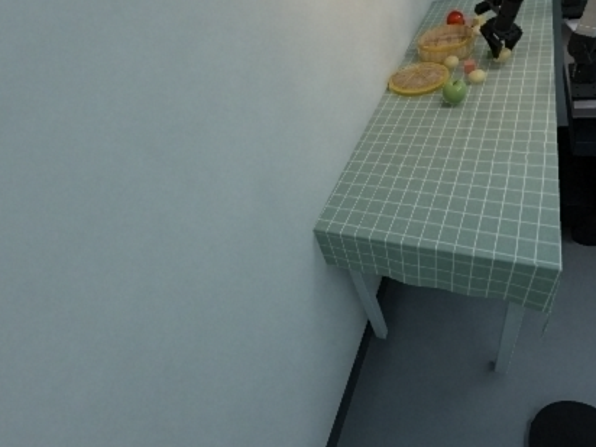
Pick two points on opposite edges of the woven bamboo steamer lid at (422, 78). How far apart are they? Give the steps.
Actual size ≈ 21.2 cm
Edges: (389, 84), (448, 74)
Apparent size = √((448 − 389)² + (84 − 74)²) = 60 px
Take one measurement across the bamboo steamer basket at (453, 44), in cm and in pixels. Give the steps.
Actual size ≈ 23.4 cm
Edges: (416, 44), (474, 44)
Apparent size = 474 − 416 = 58 px
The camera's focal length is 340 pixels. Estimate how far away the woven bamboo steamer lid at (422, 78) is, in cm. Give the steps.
Depth = focal length × actual size / apparent size = 340 × 21.2 / 60 = 120.1 cm
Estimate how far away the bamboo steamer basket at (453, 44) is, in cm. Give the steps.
Depth = focal length × actual size / apparent size = 340 × 23.4 / 58 = 137.2 cm
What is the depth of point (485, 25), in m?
1.123
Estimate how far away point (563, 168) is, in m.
1.526
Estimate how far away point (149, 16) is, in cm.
43.5
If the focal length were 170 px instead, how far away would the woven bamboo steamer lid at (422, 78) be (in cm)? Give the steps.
Depth = focal length × actual size / apparent size = 170 × 21.2 / 60 = 60.1 cm
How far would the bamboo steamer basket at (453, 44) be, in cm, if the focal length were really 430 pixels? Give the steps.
Depth = focal length × actual size / apparent size = 430 × 23.4 / 58 = 173.5 cm
